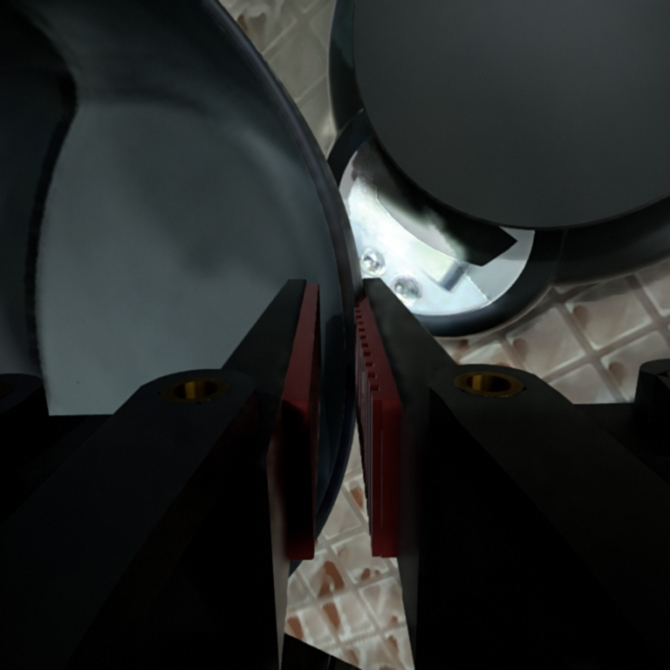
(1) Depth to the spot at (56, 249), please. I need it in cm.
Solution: 19.0 cm
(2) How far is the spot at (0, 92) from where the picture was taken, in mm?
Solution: 172 mm
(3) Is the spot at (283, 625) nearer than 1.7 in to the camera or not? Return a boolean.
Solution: False
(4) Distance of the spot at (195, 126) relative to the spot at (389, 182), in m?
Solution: 0.067 m
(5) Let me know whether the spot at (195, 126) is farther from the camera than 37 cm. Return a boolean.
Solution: False
